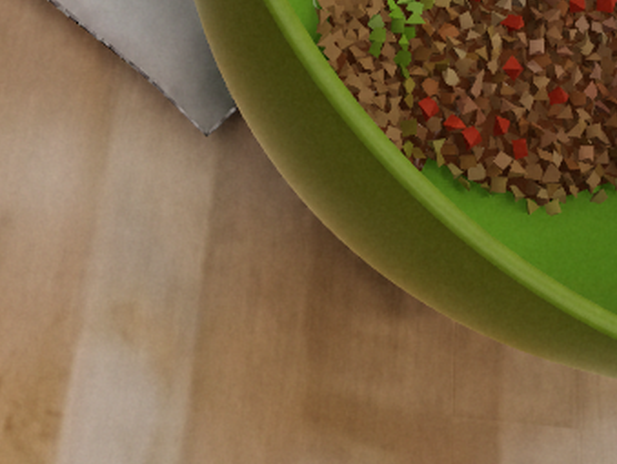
Input: Can you tell me whether the spot at pixel <383, 312> or the spot at pixel <310, 135> is closer to the camera?
Output: spot at pixel <310, 135>
Input: Measure the straight-line distance from the brown granules at pixel <514, 102> to the spot at pixel <383, 312>. Answer in m.
Output: 0.065
Input: Let me know the depth of the spot at pixel <133, 111>. Answer in m.
Output: 0.174
Input: How much distance lies between the spot at pixel <514, 342> and the spot at pixel <159, 335>, point to point? Answer in m.
Output: 0.083
Input: How far into the scene is the brown granules at pixel <514, 102>, counting from the camera? Answer in m.
Output: 0.191
Input: Depth comparison between the spot at pixel <514, 342> and the spot at pixel <151, 80>: which is farther?
Output: spot at pixel <151, 80>
Input: Say the depth of the spot at pixel <237, 322>. Answer in m.
Output: 0.171
